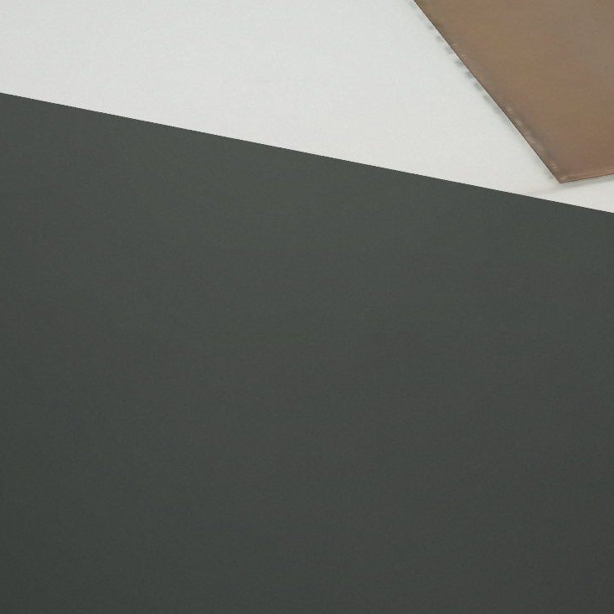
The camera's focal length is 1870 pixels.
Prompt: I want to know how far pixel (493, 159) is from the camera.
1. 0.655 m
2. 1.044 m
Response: 1

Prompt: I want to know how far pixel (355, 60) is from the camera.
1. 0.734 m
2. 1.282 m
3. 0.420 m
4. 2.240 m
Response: 1

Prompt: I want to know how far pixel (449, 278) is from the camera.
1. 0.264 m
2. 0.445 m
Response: 2

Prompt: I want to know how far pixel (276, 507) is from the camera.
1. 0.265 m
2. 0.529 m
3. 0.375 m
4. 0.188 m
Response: 3

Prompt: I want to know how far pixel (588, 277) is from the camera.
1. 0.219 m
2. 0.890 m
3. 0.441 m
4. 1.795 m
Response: 3

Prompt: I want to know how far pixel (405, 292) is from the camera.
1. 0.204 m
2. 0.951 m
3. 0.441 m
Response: 3

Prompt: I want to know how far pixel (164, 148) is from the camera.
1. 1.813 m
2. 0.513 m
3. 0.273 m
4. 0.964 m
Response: 2

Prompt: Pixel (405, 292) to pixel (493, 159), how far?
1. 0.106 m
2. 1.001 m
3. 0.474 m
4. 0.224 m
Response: 4

